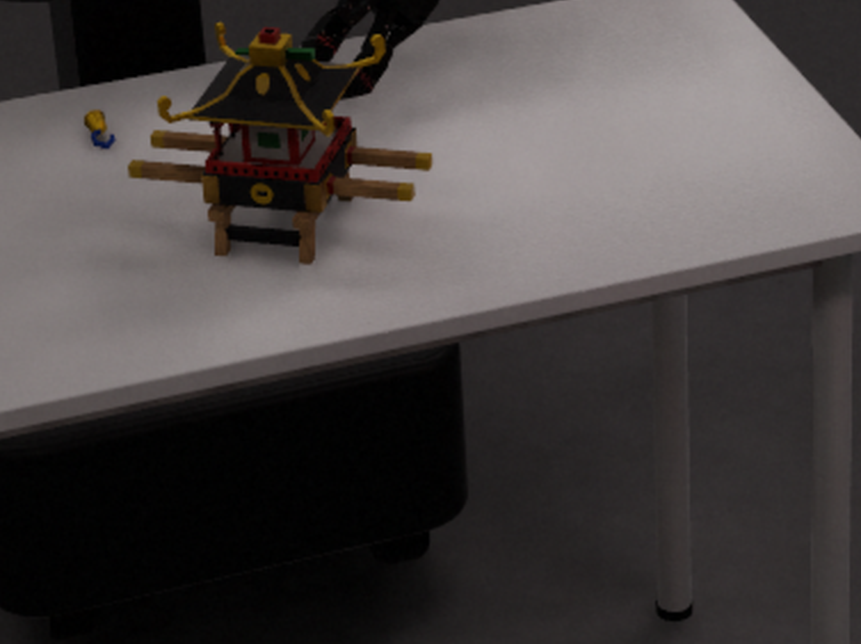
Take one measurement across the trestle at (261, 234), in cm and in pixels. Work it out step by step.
Physical size ≈ 9.8 cm
Opposite edges: (215, 230), (314, 239)
Size in the image = √((314 - 215)² + (239 - 230)²) = 99 px
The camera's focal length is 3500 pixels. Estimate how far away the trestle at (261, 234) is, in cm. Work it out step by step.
Distance from the camera = focal length × physical size / size in the image = 3500 × 9.8 / 99 = 346.5 cm
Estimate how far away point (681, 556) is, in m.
4.100
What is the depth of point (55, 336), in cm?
319.9
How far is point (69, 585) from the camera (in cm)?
397.7
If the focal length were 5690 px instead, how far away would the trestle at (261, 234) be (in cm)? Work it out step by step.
Distance from the camera = focal length × physical size / size in the image = 5690 × 9.8 / 99 = 563.3 cm
